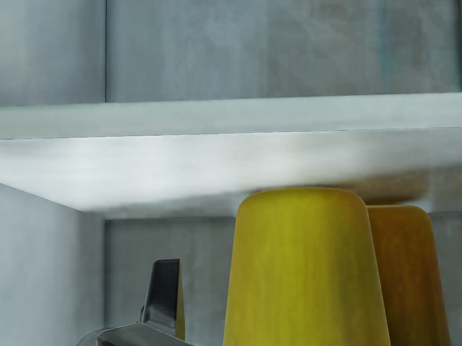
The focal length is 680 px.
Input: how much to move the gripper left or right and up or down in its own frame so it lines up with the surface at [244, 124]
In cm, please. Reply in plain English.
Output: The sideways and vertical offset from the gripper's axis to the surface at [244, 124] is 2.3 centimetres left and 3.5 centimetres up.
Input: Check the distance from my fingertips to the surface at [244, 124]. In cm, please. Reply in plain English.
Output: The gap between the jaw tips and the surface at [244, 124] is about 4.4 centimetres.
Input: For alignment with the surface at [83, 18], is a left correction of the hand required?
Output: yes
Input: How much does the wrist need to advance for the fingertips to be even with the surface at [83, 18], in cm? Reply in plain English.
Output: The axial distance from the jaws to the surface at [83, 18] is 25.9 centimetres.
